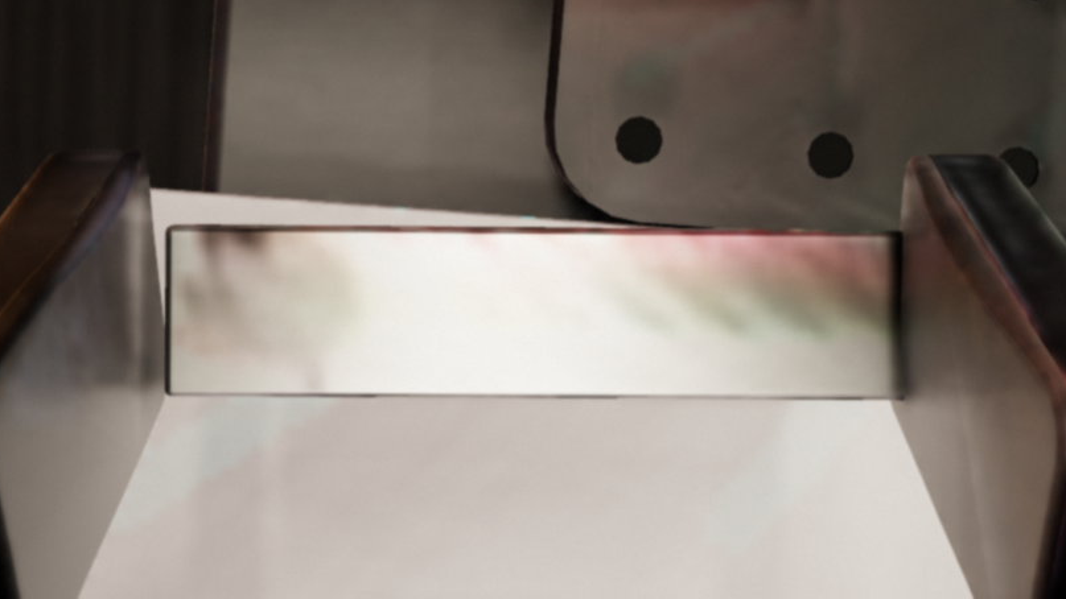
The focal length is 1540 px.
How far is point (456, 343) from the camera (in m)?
0.118
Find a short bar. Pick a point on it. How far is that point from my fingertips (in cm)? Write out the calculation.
Where the fingertips would meet: at (529, 238), depth ≈ 12.7 cm
Short bar: at (785, 334), depth ≈ 11.9 cm
Forward = object depth - fingertip depth = 11.9 - 12.7 = -0.8 cm
Right of the fingertips ≈ 2.0 cm
Down from the fingertips ≈ 0.7 cm
Distance = √(forward² + right² + down²) = √((-0.8)² + 2.0² + 0.7²) = 2.3 cm
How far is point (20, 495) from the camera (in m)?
0.090
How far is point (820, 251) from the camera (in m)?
0.119
